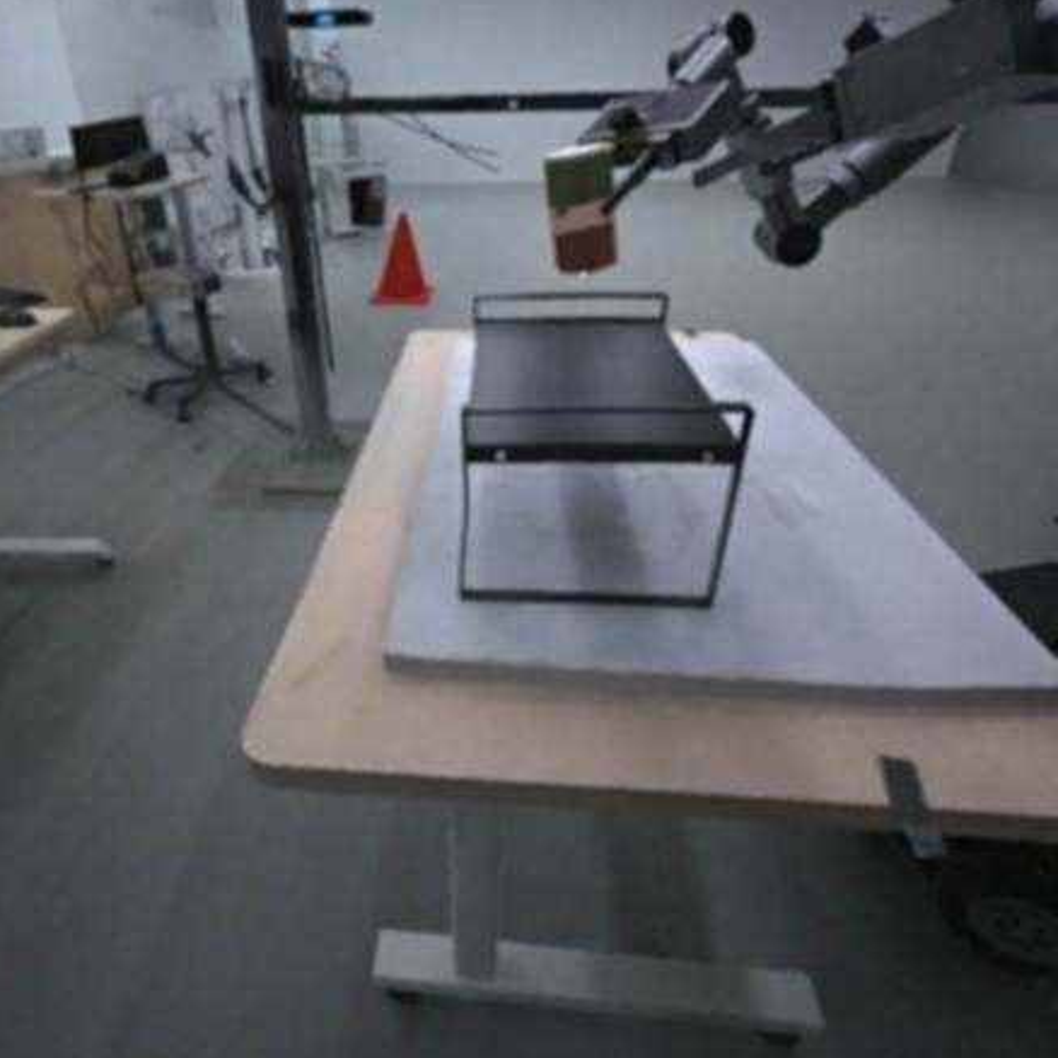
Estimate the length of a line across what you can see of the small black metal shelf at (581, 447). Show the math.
Real span ≈ 20.8 cm
Endpoints: (461, 443), (746, 453)
Apparent span = √((746 − 461)² + (453 − 443)²) = 285 px
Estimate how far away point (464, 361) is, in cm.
113.2
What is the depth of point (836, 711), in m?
0.511
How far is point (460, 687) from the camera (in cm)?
54.0
